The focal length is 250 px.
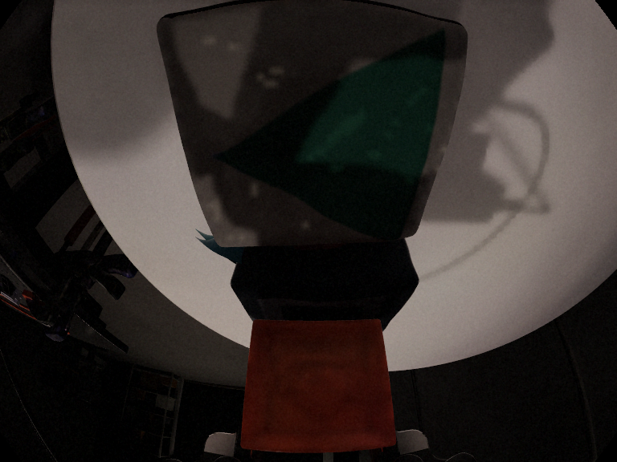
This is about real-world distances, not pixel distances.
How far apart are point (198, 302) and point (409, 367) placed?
491 mm

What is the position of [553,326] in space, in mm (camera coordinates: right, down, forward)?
(893, 346, 566)

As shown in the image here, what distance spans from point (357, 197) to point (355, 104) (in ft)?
0.09

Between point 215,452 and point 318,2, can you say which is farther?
point 215,452

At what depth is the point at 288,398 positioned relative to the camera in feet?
0.26

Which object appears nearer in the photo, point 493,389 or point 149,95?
point 149,95

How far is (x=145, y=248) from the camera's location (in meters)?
0.21

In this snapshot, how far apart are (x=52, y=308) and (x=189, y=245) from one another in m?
0.23

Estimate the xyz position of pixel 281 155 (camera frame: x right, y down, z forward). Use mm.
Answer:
(-7, -19, 61)

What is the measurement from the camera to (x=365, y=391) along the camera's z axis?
0.08 metres

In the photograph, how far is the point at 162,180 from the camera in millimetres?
156

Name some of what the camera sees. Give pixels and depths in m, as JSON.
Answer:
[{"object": "small red-orange cube toy", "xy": [300, 400], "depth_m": 0.077}]

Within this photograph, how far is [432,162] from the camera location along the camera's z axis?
0.204ft

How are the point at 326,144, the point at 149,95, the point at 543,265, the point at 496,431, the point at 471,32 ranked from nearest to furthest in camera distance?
the point at 326,144 → the point at 471,32 → the point at 149,95 → the point at 543,265 → the point at 496,431

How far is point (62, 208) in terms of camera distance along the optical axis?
105.5 cm

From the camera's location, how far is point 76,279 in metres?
0.25

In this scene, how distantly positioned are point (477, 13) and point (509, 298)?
37.2 centimetres

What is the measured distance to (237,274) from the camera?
100 mm
